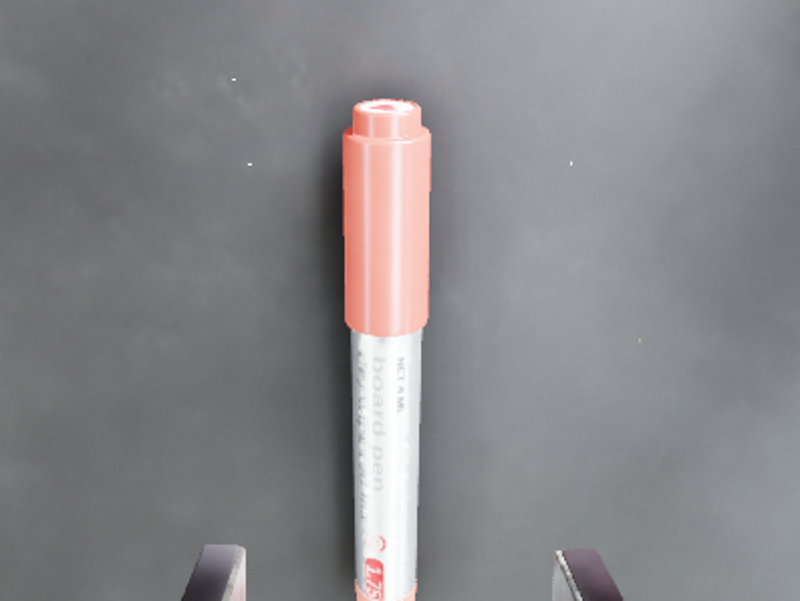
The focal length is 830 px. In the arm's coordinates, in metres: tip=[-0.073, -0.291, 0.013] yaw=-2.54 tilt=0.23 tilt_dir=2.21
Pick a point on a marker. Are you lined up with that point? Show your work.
Marker: at (385, 561)
Going straight down, the gripper lands at: (386, 412)
Error right in the image ≈ 0.001 m
Error up in the image ≈ -0.047 m
Image right, in the arm's axes = (cos(yaw), sin(yaw)) = (cos(-2.54), sin(-2.54)) = (-0.824, -0.566)
Image up, in the arm's axes = (-sin(yaw), cos(yaw)) = (0.566, -0.824)
Move = error right · image right + error up · image up = 0.001 · (-0.824, -0.566) + (-0.047) · (0.566, -0.824) = (-0.027, 0.038) m
Target = tip + move = (-0.073, -0.291) + (-0.027, 0.038) = (-0.100, -0.253) m
Distance to move = √((-0.027)² + 0.038²) = 0.047 m
Lined up (within 0.02 m)? 0.047 ≥ 0.02, so no
